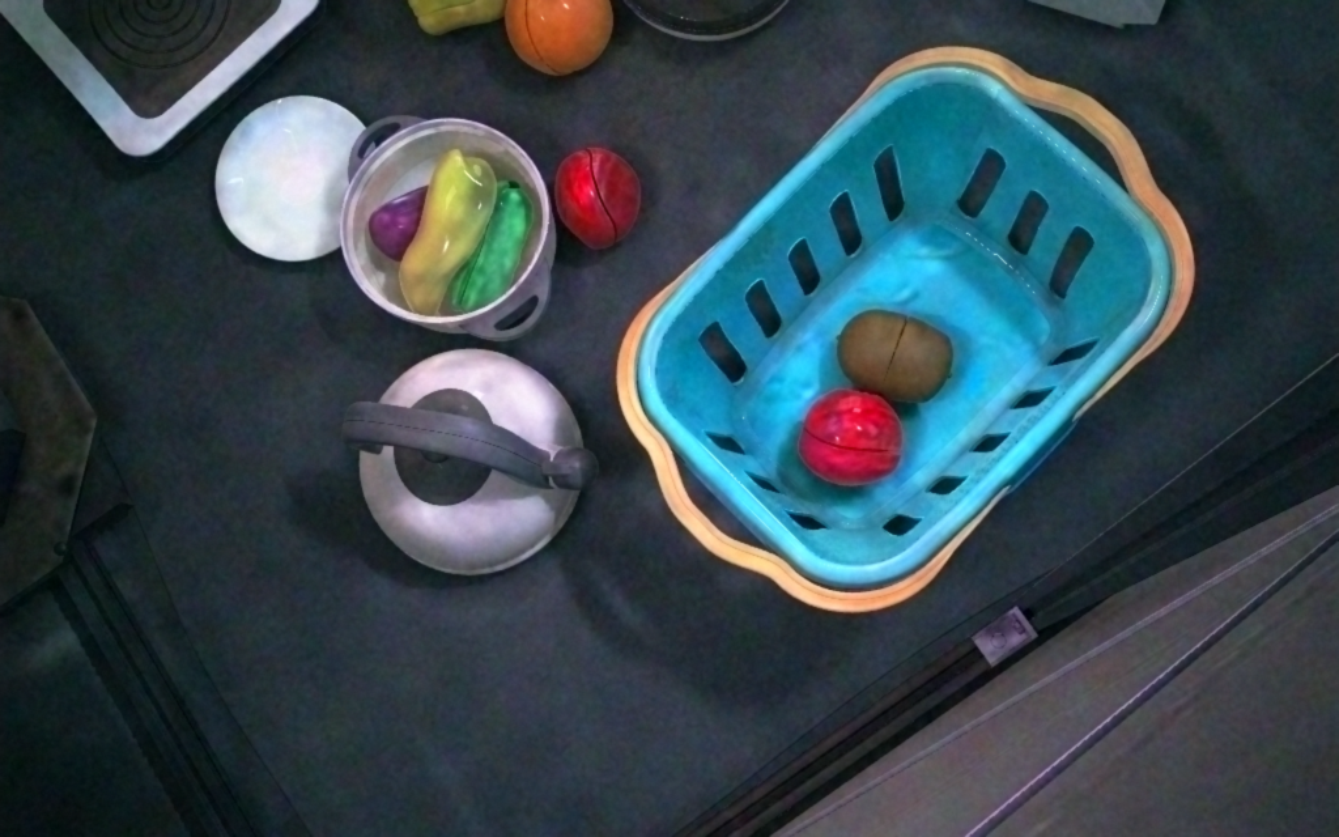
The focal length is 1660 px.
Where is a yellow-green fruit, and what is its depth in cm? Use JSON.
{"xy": [471, 198], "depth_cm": 90.4}
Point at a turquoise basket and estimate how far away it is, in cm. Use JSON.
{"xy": [913, 100], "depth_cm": 83.0}
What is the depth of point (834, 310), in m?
0.933
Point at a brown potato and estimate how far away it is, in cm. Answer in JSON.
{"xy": [900, 364], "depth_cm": 87.9}
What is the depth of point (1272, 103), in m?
0.928
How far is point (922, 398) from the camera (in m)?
0.890
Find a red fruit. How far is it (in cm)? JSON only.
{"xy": [864, 423], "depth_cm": 86.9}
